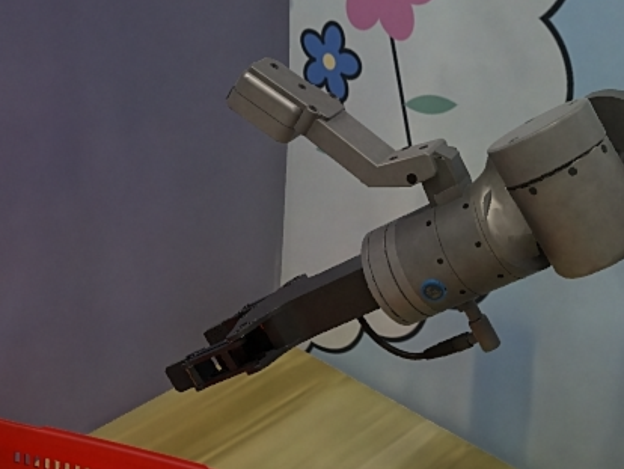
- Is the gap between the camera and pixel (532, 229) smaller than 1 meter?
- Yes
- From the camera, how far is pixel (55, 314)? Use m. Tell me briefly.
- Roughly 0.769 meters.
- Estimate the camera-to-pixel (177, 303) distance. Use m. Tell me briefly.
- About 0.858 meters.
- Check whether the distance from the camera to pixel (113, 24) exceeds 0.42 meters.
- Yes
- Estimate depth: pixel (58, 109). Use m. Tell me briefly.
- About 0.706 meters from the camera.
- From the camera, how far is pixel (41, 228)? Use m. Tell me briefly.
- Looks like 0.733 meters.
